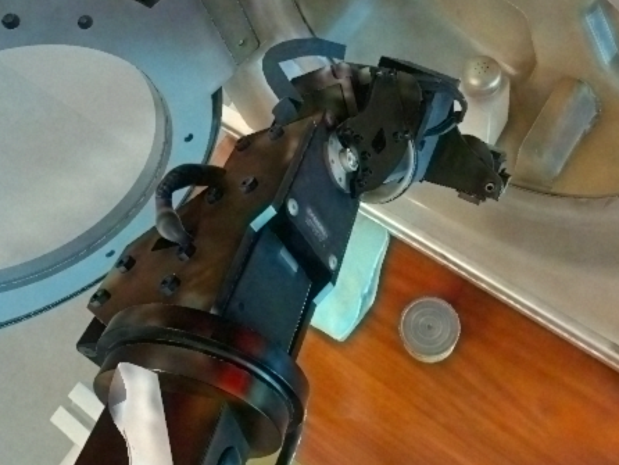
The estimated distance from the surface at <553, 246> to the surface at <254, 450> is 26.7 centimeters.
The surface at <231, 401> appears at a camera distance of 10.8 centimeters.
The image puts the surface at <553, 246> at a depth of 33.1 centimeters.
In this photo, of the surface at <254, 450> and the surface at <572, 27>, the more distant one is the surface at <572, 27>.
The straight-line distance between the surface at <231, 401> and the surface at <572, 27> is 30.2 centimeters.
Between the surface at <256, 429> and the surface at <186, 396>, the distance is 1.7 centimeters.
Between the surface at <186, 396> and the surface at <344, 321>, the nearer to the camera turns out to be the surface at <186, 396>.
The range from the camera to the surface at <256, 429> is 11.6 centimeters.
